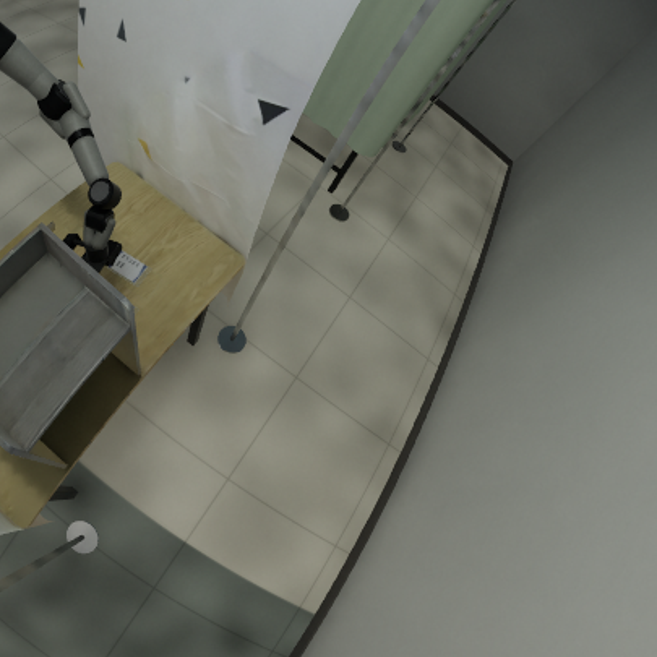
How much farther off is the spot at (65, 206) than the spot at (12, 317) (cm)?
Answer: 44.9cm
Which lies at the greater depth: the white id card at (128, 270) or the spot at (46, 88)?
Answer: the white id card at (128, 270)
From the camera's point of view, which is nearer: the spot at (112, 343) or the spot at (159, 334)?
Answer: the spot at (112, 343)
Check which of the spot at (20, 406) and the spot at (302, 211) is farther from the camera.
Answer: the spot at (302, 211)
how far away is the spot at (65, 206) from the white id card at (128, 270)
(Unit: cm)
Answer: 33.1cm
Can you estimate how far the spot at (159, 334) is from the spot at (46, 88) (cm)?
Answer: 70.4cm
